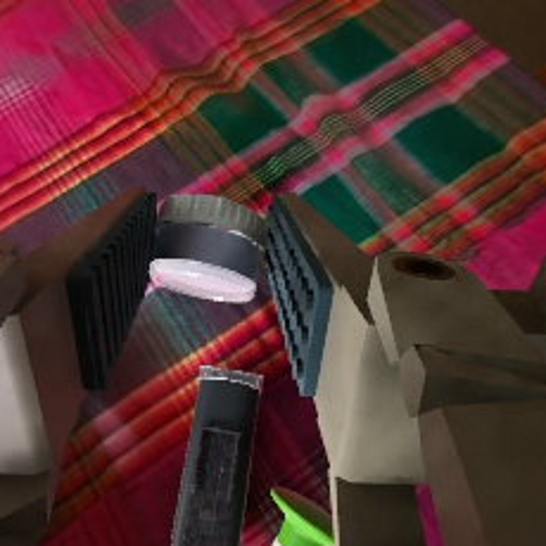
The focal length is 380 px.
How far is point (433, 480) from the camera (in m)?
0.020
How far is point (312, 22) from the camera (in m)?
0.229
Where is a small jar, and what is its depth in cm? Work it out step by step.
Position in the image: (212, 252)
Edges: (154, 251), (258, 272)
Size in the image = √((258 - 154)² + (272 - 251)²) = 106 px
Real size ≈ 2.5 cm
Depth = focal length × real size / size in the image = 380 × 2.5 / 106 = 9.0 cm
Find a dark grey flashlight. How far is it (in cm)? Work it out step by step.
Position in the image: (219, 504)
Edges: (185, 458), (248, 469)
Size in the image = √((248 - 185)² + (469 - 458)²) = 64 px
Real size ≈ 2.5 cm
Depth = focal length × real size / size in the image = 380 × 2.5 / 64 = 14.8 cm
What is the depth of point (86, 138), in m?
0.221
